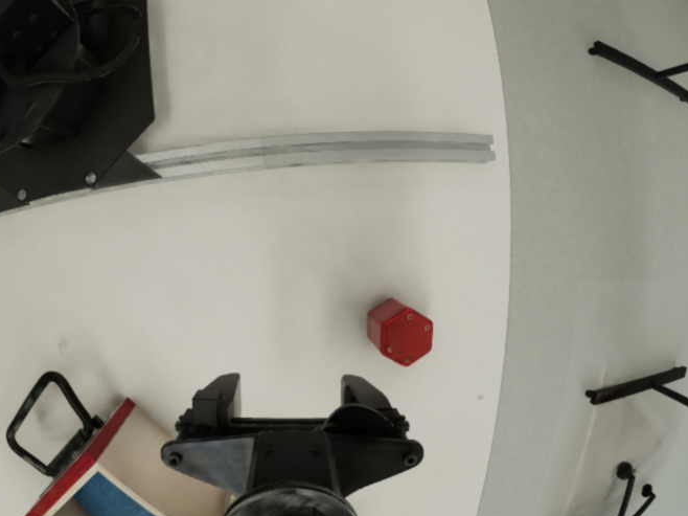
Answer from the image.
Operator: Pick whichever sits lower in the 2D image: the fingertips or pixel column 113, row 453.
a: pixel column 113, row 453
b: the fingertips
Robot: a
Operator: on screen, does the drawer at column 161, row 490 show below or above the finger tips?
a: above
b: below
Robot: b
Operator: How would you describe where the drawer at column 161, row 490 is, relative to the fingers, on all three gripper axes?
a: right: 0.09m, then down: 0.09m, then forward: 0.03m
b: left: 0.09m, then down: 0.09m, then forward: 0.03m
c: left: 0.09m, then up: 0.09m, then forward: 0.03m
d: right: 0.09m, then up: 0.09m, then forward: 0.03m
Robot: b
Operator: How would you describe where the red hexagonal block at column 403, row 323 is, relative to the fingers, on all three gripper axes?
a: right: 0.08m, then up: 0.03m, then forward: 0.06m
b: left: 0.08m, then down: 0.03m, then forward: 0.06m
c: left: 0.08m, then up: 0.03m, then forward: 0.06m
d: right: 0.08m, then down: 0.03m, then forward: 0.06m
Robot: a
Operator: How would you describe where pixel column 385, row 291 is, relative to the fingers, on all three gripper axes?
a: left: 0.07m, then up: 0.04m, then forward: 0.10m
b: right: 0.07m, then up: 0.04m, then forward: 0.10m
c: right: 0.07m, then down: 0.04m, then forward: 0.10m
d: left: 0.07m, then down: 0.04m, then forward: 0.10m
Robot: b
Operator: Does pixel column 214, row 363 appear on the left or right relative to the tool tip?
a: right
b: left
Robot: b
